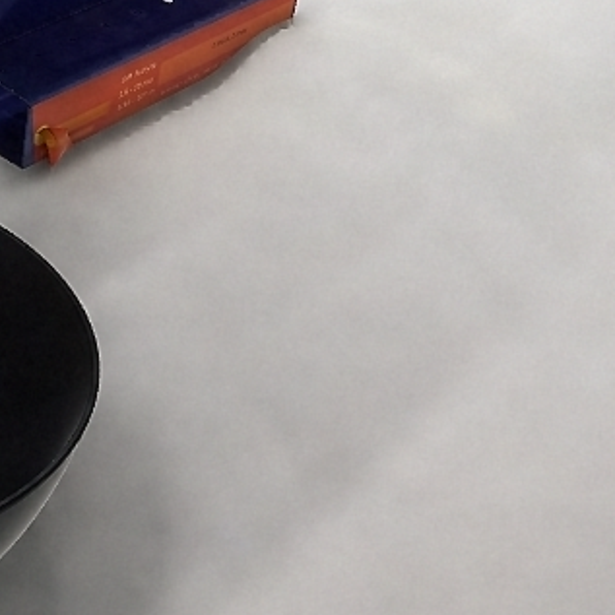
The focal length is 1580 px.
[request] How far off is the spot at pixel <187, 321> from whoever took this picture?
[reply] Its depth is about 0.586 meters.
[request] How far off is the spot at pixel <388, 53> from whoever took this picture?
[reply] Its depth is about 0.753 meters.
[request] How far off is the spot at pixel <476, 150> from whoever took this picture?
[reply] Its depth is about 0.705 meters.
[request] How far off is the spot at pixel <493, 47> from whoever took this picture?
[reply] Its depth is about 0.798 meters.
[request] How far off is the spot at pixel <425, 582> from whoever took this picture?
[reply] Its depth is about 0.501 meters.
[request] How far off is the spot at pixel <111, 206> from whoever took this picture?
[reply] Its depth is about 0.632 meters.
